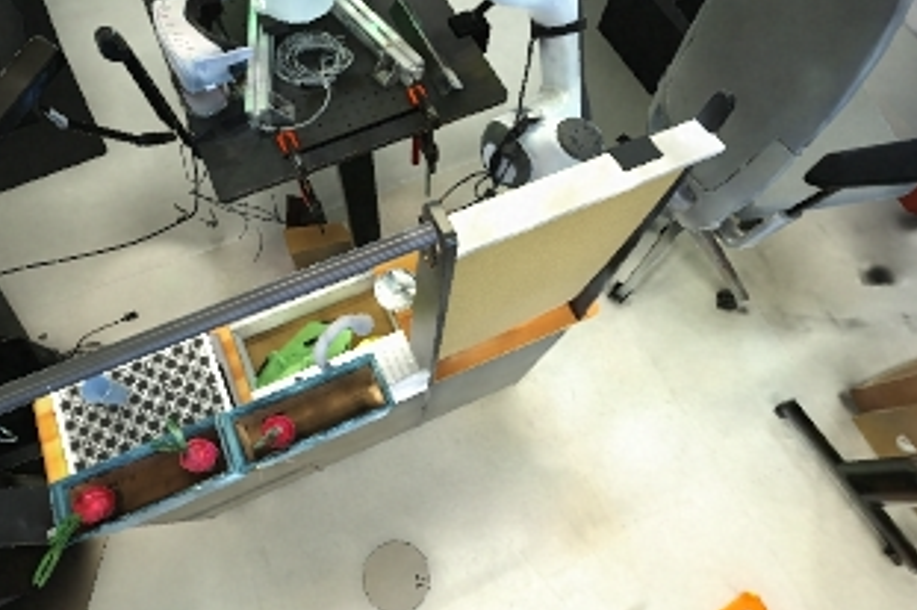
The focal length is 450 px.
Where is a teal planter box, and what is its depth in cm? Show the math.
Pixel: (140, 487)
Edge pixels: (131, 451), (157, 515)
Apparent span = √((157 − 131)² + (515 − 451)²) = 69 px
True span ≈ 11.2 cm
Distance = focal length × true span / apparent span = 450 × 11.2 / 69 = 73.0 cm
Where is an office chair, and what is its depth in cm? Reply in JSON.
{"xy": [809, 69], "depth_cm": 78.2}
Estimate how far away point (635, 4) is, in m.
1.730
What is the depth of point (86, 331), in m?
1.538
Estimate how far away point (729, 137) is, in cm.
98.4
